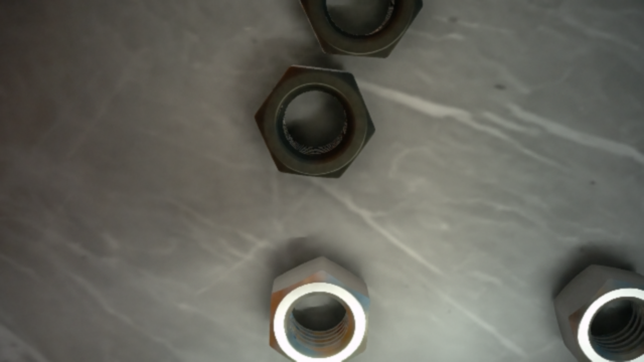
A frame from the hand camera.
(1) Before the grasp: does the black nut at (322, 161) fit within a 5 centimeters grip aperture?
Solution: Yep
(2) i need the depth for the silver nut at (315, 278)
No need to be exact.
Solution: About 14 centimeters
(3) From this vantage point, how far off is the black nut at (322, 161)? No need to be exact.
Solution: About 13 centimeters
